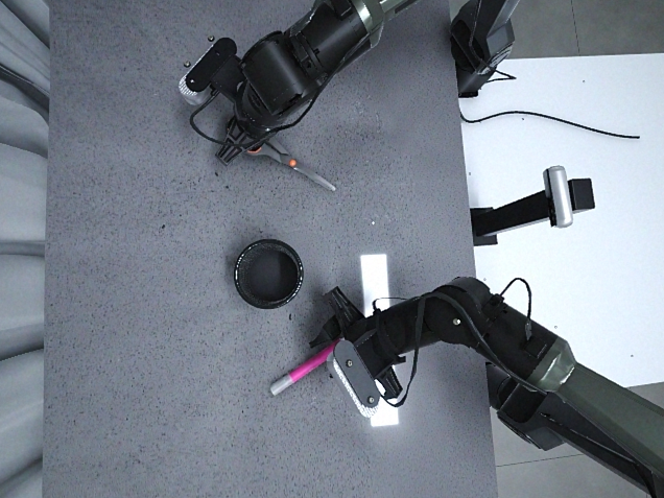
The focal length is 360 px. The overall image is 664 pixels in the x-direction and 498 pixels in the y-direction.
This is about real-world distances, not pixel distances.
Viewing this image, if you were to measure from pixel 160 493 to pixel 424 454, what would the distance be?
1.275 feet

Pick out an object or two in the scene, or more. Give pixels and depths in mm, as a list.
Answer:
- black mesh bin (280,270): 550 mm
- pink pen (317,360): 531 mm

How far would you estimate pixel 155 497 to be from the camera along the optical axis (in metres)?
0.505

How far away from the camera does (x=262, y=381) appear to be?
53.5 cm

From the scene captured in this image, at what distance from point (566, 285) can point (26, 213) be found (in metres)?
0.919

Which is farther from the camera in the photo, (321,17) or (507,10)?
(507,10)

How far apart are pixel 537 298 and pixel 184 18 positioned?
80.3cm

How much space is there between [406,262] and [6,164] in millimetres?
556

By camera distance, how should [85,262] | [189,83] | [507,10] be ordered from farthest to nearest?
[85,262] → [507,10] → [189,83]

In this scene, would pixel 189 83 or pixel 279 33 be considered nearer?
pixel 279 33

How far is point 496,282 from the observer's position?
69.2 cm

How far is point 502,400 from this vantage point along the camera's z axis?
566mm

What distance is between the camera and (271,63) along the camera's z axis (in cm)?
31.7

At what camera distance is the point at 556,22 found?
63.97 inches

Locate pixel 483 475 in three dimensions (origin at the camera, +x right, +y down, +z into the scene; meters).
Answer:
(0.235, 0.351, 0.553)

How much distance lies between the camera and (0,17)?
1.651 ft

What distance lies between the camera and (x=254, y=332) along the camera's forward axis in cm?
54.1

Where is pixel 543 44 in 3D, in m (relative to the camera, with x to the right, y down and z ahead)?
(0.949, -0.920, 1.606)
